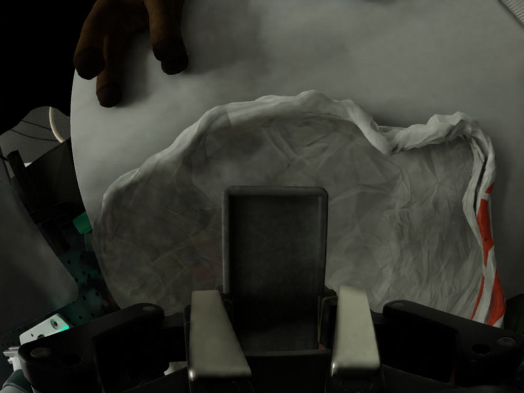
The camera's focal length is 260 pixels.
Counting only the direction the gripper points, the brown plush toy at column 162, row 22 is ahead of the jaw tips by 30 millimetres.
The gripper, to aim squarely at the brown plush toy, must move in the image up.
With respect to the fingers, the brown plush toy is located on the left.
